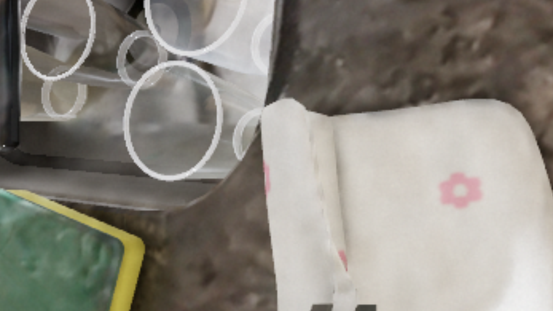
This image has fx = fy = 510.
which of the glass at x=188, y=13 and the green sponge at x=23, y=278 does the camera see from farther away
The glass.

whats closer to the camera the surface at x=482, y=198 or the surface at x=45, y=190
The surface at x=482, y=198.

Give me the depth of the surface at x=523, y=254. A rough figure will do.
20 centimeters.

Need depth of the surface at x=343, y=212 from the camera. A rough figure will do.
25 centimeters.

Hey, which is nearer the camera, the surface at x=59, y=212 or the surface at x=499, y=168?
The surface at x=499, y=168.

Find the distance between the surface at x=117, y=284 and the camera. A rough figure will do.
30 centimeters.

